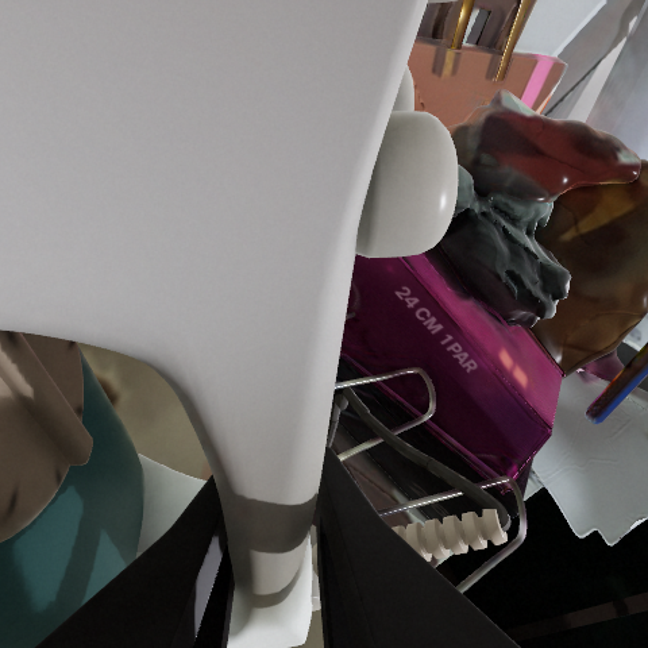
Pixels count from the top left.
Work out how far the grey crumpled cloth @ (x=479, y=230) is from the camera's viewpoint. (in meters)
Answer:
0.395 m
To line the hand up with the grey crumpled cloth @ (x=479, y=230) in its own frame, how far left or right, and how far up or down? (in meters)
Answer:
right by 0.158 m, then down by 0.030 m
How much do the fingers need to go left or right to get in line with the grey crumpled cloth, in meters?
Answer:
right by 0.158 m
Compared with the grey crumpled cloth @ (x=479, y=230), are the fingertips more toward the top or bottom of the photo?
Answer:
bottom
